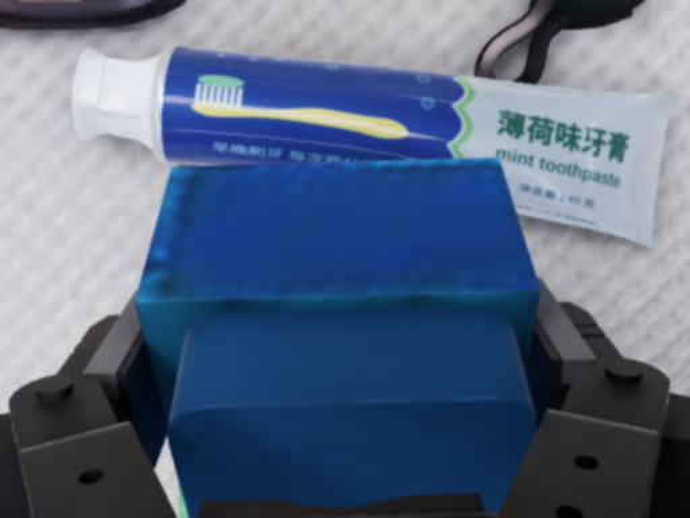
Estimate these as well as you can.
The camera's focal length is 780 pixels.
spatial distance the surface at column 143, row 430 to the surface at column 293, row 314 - 3.0cm
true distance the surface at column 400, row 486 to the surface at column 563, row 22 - 19.9cm
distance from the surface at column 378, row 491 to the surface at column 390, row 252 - 3.8cm
